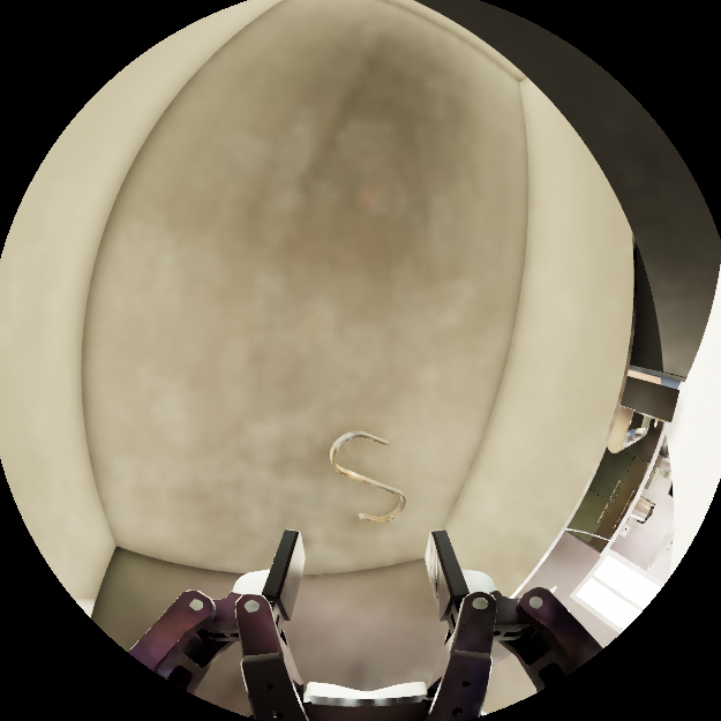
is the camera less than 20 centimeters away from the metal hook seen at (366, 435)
Yes
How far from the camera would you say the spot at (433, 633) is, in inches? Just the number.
3.7
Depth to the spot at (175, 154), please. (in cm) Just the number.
7.0
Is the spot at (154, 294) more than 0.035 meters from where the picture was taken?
Yes
